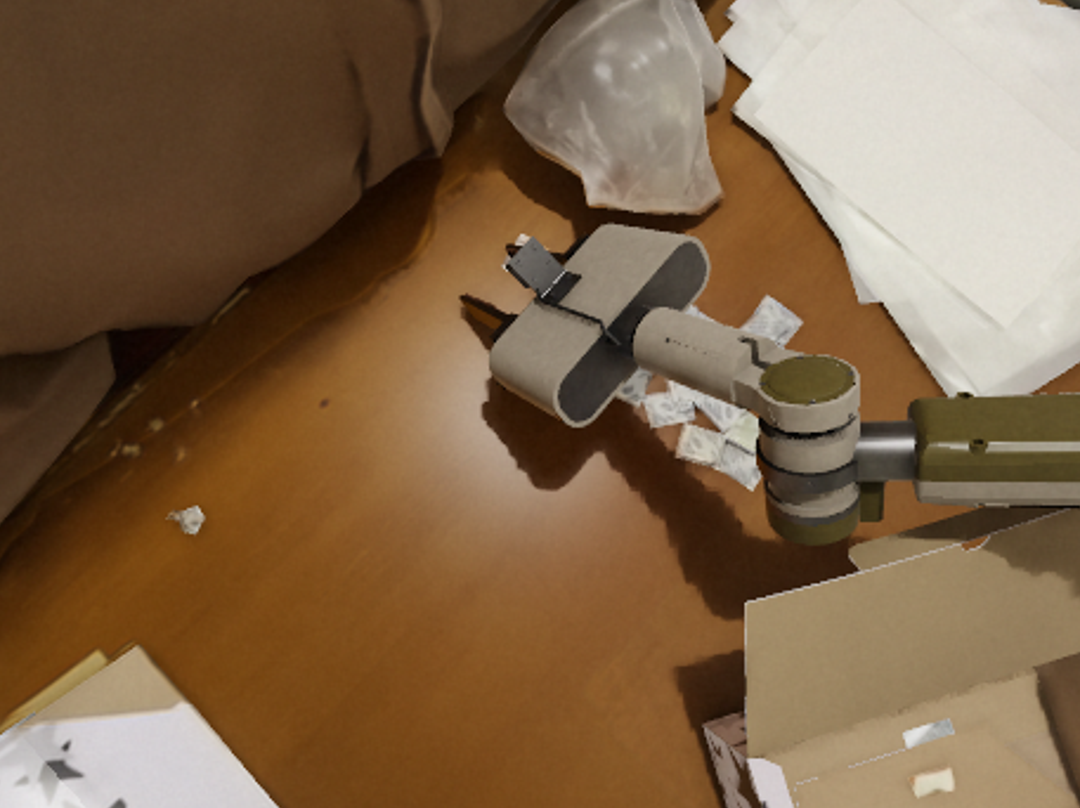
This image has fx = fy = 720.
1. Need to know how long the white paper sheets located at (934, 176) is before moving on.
0.288 m
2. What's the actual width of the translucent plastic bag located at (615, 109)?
0.181 m
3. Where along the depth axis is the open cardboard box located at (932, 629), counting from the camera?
0.443 m
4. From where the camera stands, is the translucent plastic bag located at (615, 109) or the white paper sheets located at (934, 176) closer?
the translucent plastic bag
